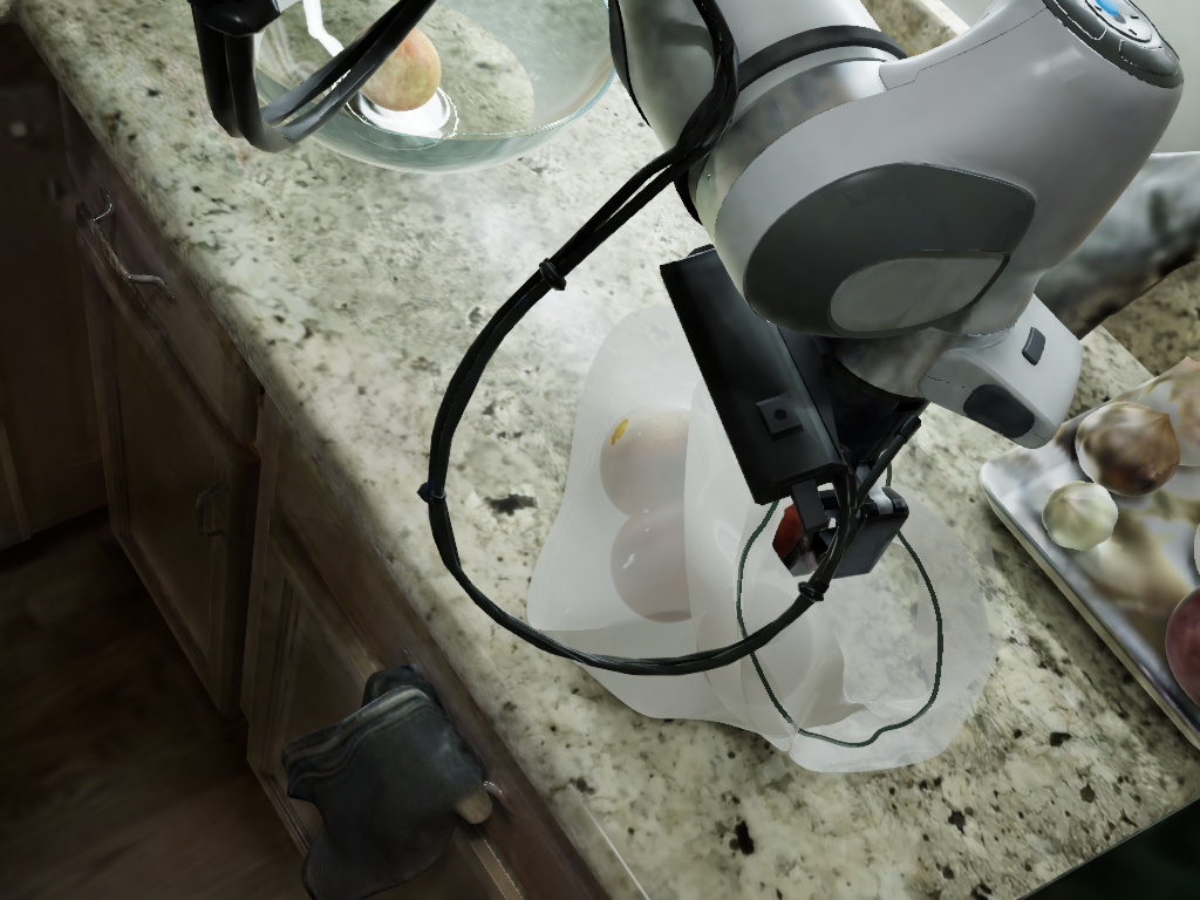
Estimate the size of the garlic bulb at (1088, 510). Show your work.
Real size ≈ 4.7 cm
Edge pixels: (1048, 533), (1111, 498)
Size in the image = √((1111 - 1048)² + (533 - 498)²) = 72 px
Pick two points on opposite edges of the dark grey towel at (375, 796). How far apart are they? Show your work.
Real size ≈ 11.7 cm
Edge pixels: (328, 725), (425, 871)
Size in the image = √((425 - 328)² + (871 - 725)²) = 175 px
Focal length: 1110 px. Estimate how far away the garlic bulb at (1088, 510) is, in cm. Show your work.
Depth = focal length × real size / size in the image = 1110 × 4.7 / 72 = 72.5 cm
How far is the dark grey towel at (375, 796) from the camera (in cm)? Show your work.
Depth = focal length × real size / size in the image = 1110 × 11.7 / 175 = 74.2 cm
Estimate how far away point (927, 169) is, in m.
0.378
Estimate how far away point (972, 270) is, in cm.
40.8
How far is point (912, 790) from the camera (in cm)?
64.4
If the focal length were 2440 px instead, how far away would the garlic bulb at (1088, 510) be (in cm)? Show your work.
Depth = focal length × real size / size in the image = 2440 × 4.7 / 72 = 159.3 cm
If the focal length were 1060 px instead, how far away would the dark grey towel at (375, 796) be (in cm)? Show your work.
Depth = focal length × real size / size in the image = 1060 × 11.7 / 175 = 70.9 cm
